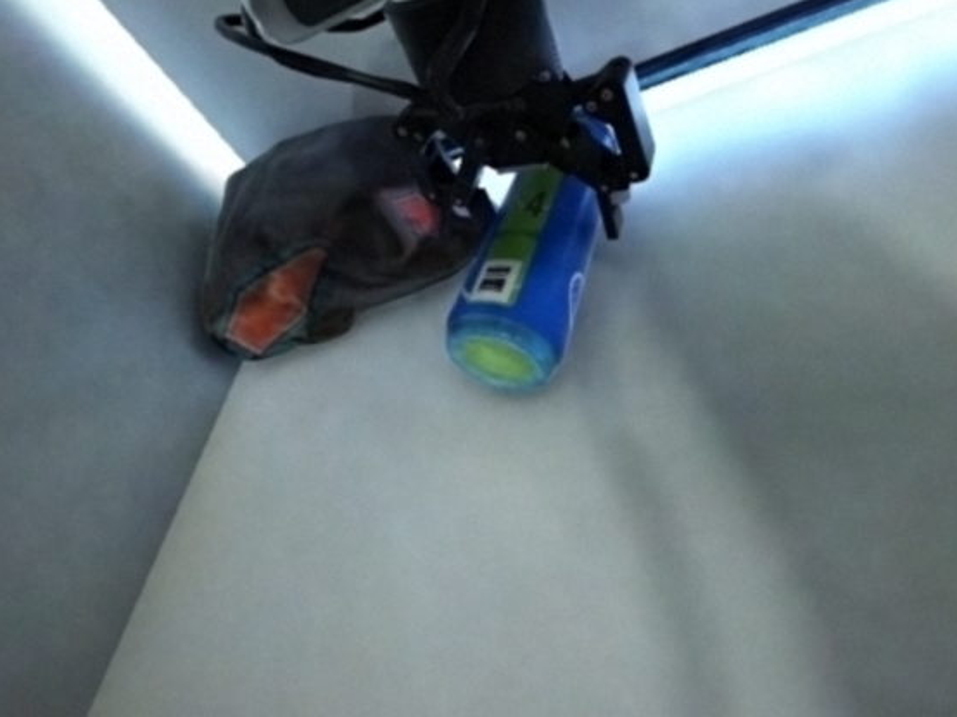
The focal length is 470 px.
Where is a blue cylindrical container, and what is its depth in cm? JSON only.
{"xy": [488, 318], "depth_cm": 24.1}
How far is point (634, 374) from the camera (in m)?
0.27
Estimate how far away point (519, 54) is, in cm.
21.3
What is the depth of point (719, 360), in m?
0.26
